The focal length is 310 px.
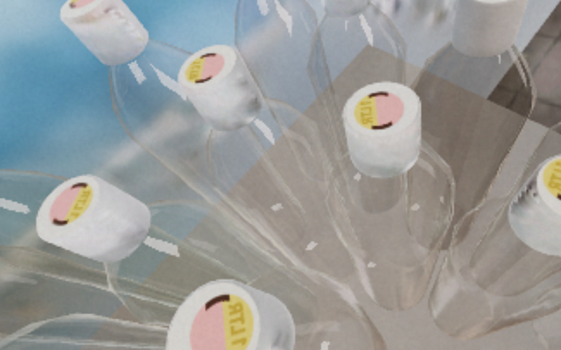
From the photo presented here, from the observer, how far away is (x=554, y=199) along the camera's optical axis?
8.4 cm

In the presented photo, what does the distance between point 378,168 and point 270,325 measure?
68 millimetres

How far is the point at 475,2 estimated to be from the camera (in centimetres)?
12.4

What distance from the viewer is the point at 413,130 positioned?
103 millimetres

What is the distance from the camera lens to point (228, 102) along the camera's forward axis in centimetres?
13.8

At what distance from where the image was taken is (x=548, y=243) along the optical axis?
9.1cm

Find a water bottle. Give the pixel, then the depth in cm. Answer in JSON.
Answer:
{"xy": [522, 254], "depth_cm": 10.6}

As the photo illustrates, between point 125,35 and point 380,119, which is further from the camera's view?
point 125,35

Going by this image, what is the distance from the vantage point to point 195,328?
8.2cm

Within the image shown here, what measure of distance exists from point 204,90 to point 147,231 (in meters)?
0.063

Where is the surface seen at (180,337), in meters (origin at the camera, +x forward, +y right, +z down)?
(0.082, -0.025, 0.043)

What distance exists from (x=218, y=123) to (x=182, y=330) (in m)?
0.090

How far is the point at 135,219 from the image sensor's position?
13.5cm

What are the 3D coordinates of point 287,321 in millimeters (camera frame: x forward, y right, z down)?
(91, 3, 45)

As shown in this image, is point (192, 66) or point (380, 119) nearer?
point (380, 119)

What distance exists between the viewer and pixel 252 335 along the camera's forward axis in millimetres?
76

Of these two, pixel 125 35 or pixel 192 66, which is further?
pixel 125 35

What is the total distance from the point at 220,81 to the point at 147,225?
6.7cm
